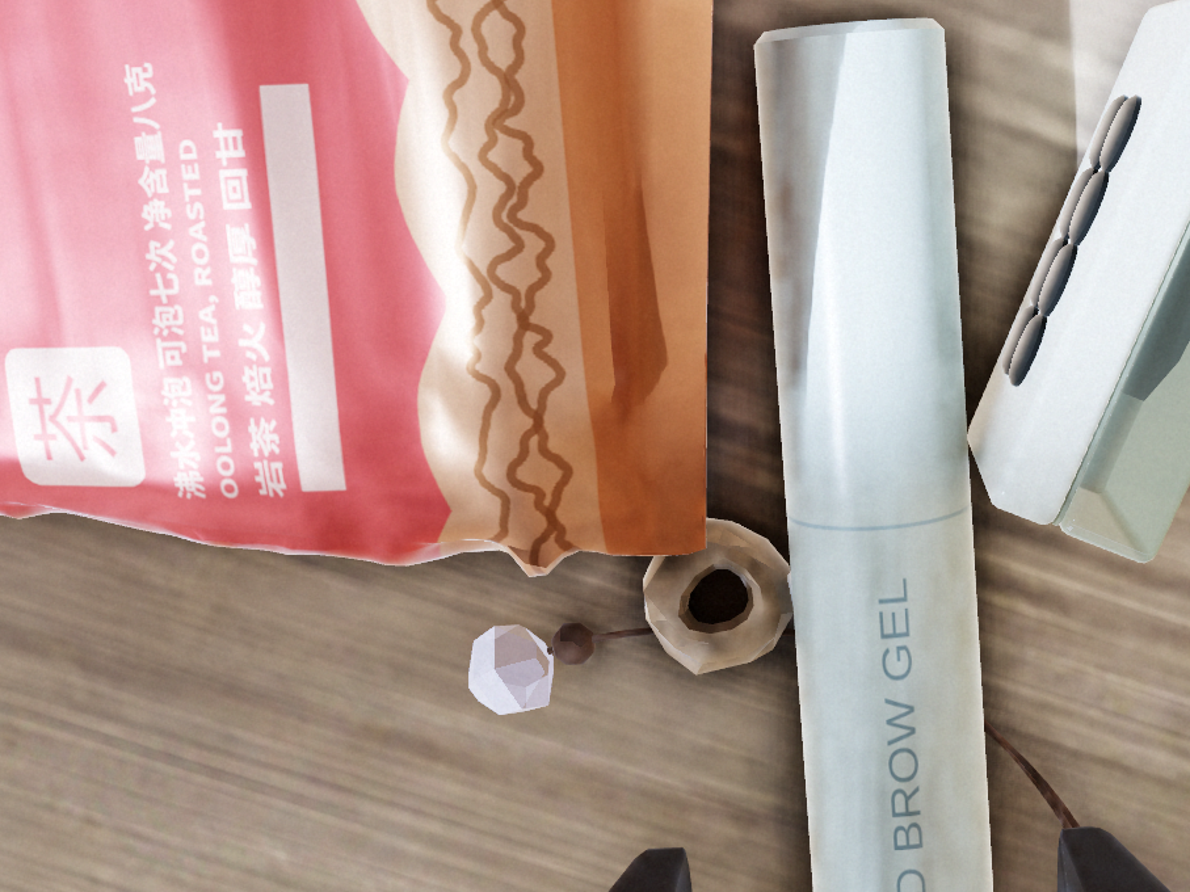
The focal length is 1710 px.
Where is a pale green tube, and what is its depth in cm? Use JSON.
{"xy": [825, 224], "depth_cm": 12.7}
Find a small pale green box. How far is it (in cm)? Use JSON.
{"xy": [1147, 373], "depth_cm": 11.9}
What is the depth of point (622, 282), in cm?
11.9
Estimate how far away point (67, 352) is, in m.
0.119
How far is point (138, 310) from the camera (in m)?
0.117
